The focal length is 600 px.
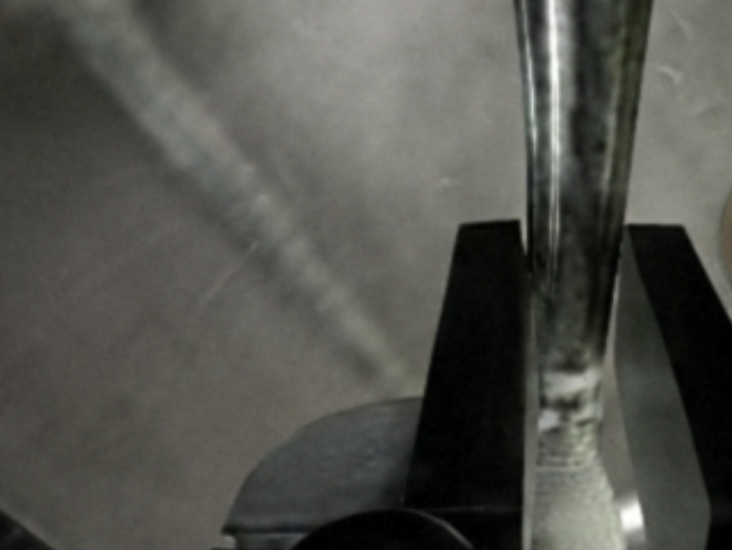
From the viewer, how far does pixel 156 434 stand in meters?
0.24

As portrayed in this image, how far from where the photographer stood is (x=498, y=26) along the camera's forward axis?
219mm

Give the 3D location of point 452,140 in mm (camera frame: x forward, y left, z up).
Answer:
(251, -39, 60)

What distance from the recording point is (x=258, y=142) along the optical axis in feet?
0.89

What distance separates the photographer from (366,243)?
28.9 centimetres

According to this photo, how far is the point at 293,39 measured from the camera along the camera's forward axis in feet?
0.80

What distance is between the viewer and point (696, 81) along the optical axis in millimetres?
212

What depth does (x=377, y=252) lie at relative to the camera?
0.953 ft

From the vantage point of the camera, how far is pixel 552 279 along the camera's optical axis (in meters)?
0.07

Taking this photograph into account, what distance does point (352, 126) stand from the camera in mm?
258

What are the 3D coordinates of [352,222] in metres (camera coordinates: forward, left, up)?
(0.284, 0.002, 0.028)

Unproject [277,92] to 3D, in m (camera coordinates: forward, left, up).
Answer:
(0.257, 0.034, 0.079)
